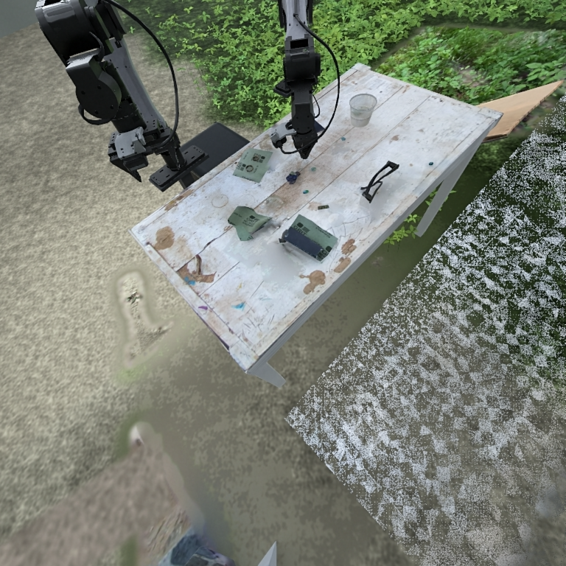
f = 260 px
(1) How far back from the lens is the curled green sandpaper at (238, 217)? (in m)
Solution: 0.774 m
(2) How far back from the lens is the flat green sandpaper sheet at (256, 175)? (in m)
Solution: 0.850 m
(3) How far back from the lens is the folded green sandpaper at (304, 228)? (in m)
Solution: 0.735 m
(4) How far back from the lens is the glasses at (390, 167)? (in m)
Solution: 0.755 m
